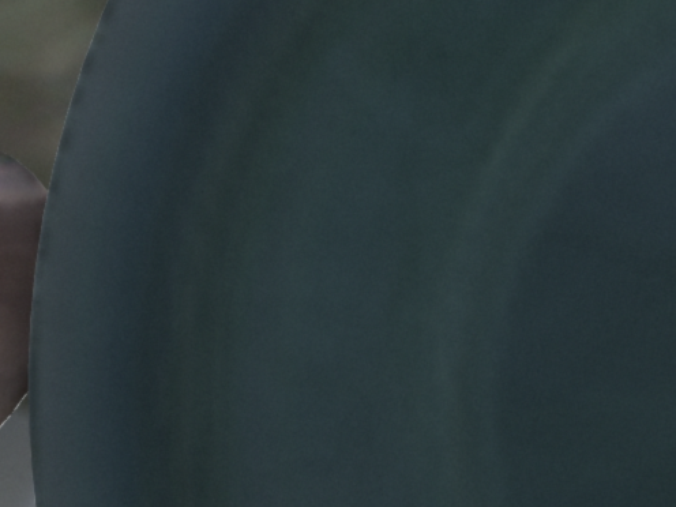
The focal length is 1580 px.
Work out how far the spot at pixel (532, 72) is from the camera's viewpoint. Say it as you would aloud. One hundred sixty-six millimetres
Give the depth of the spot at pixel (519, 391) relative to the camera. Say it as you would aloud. One hundred seventy millimetres
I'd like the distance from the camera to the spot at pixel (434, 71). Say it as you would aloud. One hundred sixty-seven millimetres
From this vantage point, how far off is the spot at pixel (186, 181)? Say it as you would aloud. One hundred seventy-two millimetres
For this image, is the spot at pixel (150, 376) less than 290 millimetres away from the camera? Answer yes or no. Yes
